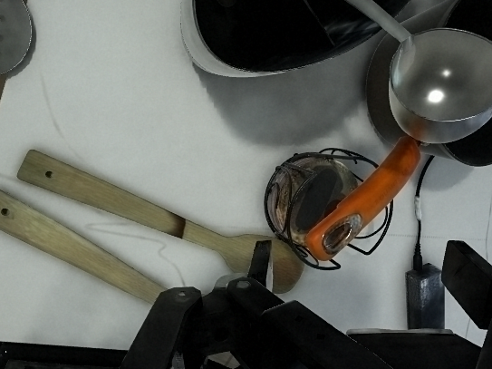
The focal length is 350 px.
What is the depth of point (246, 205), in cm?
38.9
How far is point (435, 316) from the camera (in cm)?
52.9
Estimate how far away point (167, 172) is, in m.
0.34
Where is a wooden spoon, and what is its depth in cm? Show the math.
Position in the image: (139, 208)
Edge pixels: (26, 154), (300, 277)
Size in the image = √((300 - 26)² + (277 - 154)²) = 300 px
Physical size ≈ 29.6 cm
Depth = focal length · physical size / size in the image = 350 · 29.6 / 300 = 34.5 cm
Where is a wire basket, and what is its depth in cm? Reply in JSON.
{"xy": [336, 264], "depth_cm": 36.4}
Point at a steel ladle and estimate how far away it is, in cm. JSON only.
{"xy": [438, 63], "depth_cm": 22.7}
